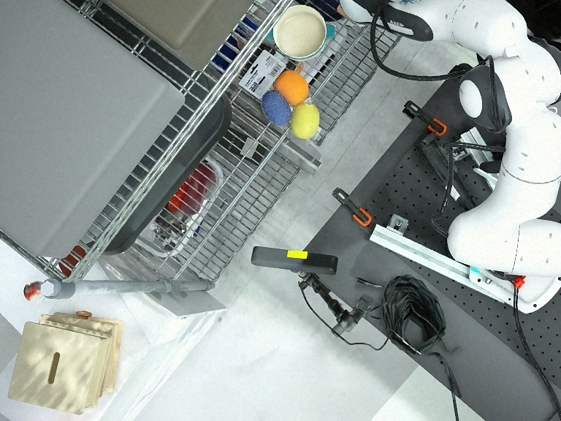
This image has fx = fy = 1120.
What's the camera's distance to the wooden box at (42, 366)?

2.34 m

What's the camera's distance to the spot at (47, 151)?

1.67 m

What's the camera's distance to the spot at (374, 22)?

2.12 m

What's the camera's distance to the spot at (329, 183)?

3.37 m

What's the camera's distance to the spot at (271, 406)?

3.34 m

